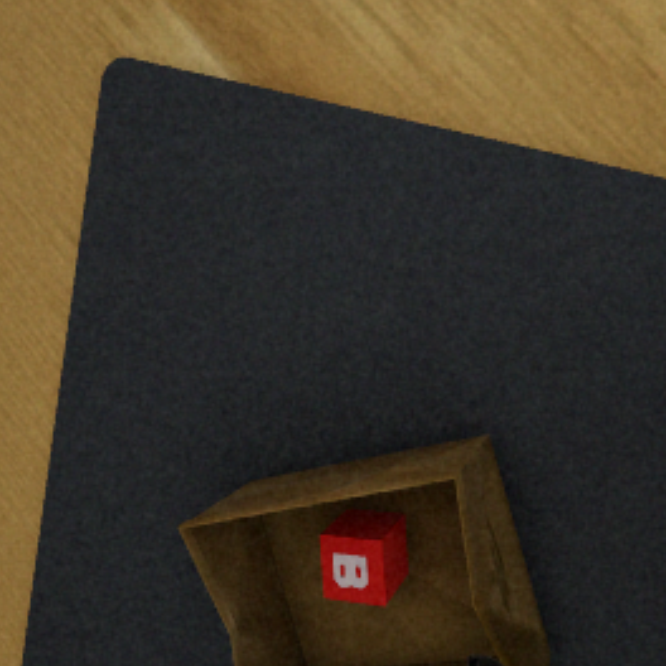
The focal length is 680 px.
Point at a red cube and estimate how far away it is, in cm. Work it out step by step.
Position in the image: (346, 546)
Edge pixels: (364, 509), (364, 602)
Size in the image = 602 − 509 = 93 px
Actual size ≈ 4.0 cm
Distance = focal length × actual size ÷ size in the image = 680 × 4.0 ÷ 93 = 29.2 cm
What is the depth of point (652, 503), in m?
0.278
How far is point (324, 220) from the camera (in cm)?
31.0
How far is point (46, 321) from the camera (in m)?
0.373
